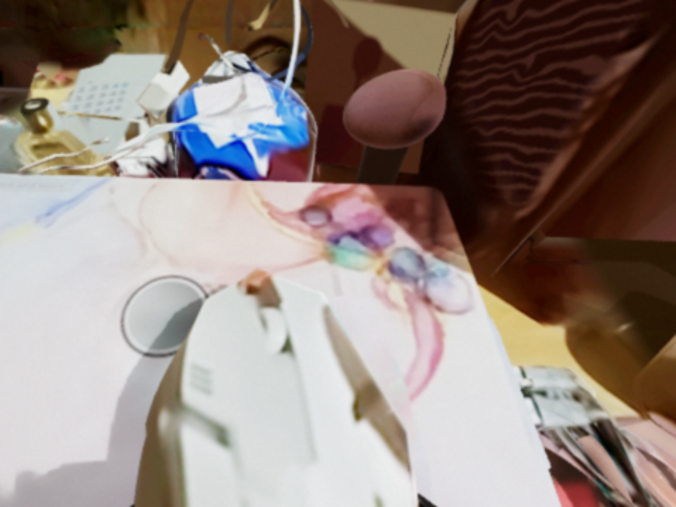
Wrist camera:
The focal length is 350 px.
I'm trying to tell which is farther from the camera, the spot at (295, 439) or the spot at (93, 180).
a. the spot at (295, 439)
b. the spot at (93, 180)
b.
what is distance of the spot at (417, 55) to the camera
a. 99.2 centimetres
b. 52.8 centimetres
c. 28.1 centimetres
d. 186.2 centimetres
c.
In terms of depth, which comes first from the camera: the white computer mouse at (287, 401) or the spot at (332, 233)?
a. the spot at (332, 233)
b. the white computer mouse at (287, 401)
b.
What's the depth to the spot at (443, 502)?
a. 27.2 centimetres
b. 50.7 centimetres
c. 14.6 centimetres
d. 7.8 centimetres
c.
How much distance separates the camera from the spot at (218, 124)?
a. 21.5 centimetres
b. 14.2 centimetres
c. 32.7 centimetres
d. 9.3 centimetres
a.
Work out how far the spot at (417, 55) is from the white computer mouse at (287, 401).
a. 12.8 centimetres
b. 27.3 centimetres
b.
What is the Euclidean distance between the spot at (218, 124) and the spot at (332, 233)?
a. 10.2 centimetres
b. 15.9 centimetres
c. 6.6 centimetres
a.
